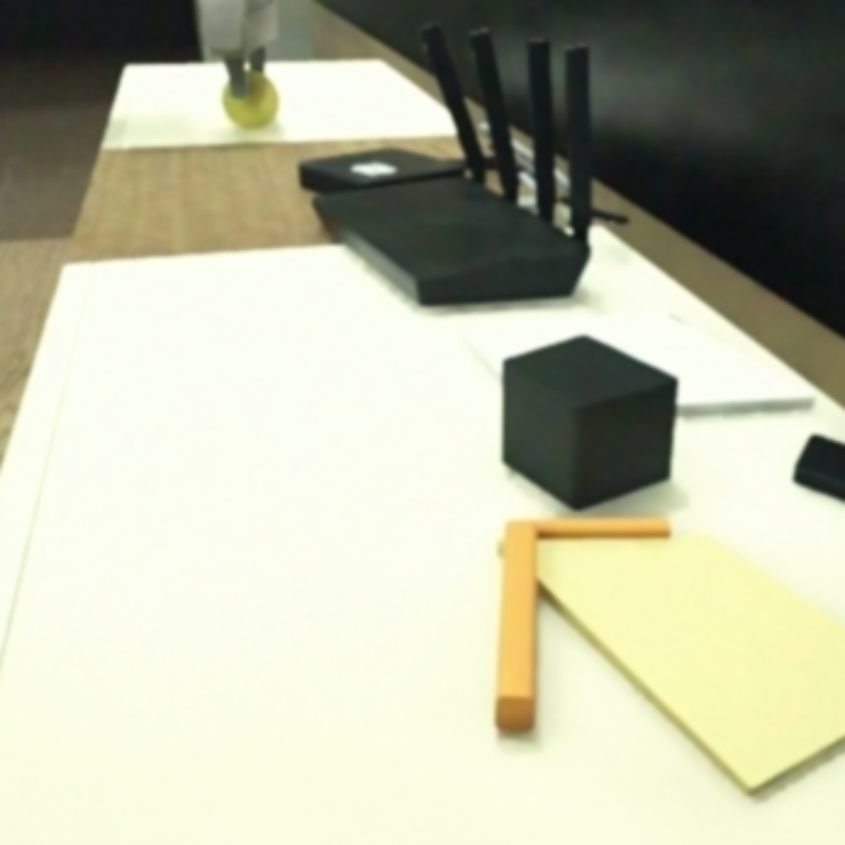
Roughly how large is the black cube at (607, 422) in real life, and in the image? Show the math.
True size ≈ 7.4 cm
Endpoints: (501, 422), (676, 422)
Size in the image = 676 − 501 = 175 px
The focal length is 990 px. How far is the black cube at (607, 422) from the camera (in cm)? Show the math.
Distance = focal length × true size ÷ size in the image = 990 × 7.4 ÷ 175 = 41.9 cm
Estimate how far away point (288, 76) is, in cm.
144.7
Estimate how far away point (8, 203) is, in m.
2.288
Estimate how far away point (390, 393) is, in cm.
50.2
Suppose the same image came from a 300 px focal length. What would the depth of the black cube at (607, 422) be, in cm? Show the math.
Distance = focal length × true size ÷ size in the image = 300 × 7.4 ÷ 175 = 12.7 cm
